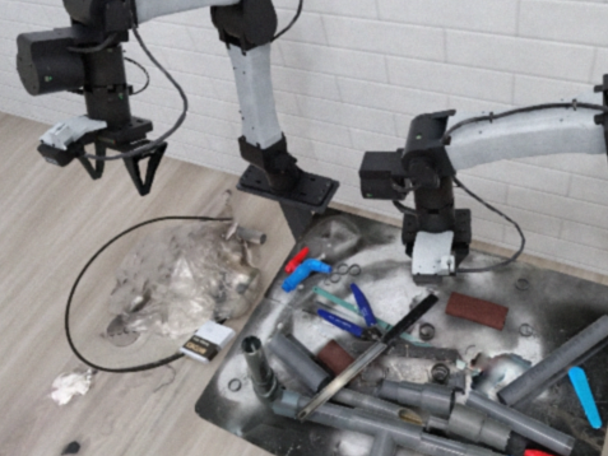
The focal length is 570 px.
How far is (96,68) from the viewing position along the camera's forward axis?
757mm

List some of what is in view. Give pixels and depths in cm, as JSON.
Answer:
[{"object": "dark gray file", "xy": [444, 353], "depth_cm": 91.3}, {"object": "clear plastic bag", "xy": [168, 277], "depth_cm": 143.8}, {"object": "long gray pipe", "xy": [529, 380], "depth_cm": 83.9}, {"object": "reddish brown sanding block", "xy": [333, 357], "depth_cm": 94.7}]

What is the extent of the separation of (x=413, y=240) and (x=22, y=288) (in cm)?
118.6

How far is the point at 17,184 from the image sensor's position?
6.084 ft

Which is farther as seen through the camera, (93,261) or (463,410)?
(93,261)

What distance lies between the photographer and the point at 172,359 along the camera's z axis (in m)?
1.33

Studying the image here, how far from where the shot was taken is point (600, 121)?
1.976 feet

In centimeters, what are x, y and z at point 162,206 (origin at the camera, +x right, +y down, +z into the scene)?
(-39.8, -6.0, 164.4)

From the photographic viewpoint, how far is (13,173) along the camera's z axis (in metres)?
1.89

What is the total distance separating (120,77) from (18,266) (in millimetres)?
1062

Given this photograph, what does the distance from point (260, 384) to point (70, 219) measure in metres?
1.08

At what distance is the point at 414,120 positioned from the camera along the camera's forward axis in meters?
0.75

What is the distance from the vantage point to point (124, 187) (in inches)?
68.04

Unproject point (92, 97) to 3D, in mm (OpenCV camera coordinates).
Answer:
(-281, -174, 776)

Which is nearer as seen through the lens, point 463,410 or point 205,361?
point 463,410

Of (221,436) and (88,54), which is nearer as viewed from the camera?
(88,54)

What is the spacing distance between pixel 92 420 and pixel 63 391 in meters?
0.10

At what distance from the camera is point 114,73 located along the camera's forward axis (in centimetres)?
76.8
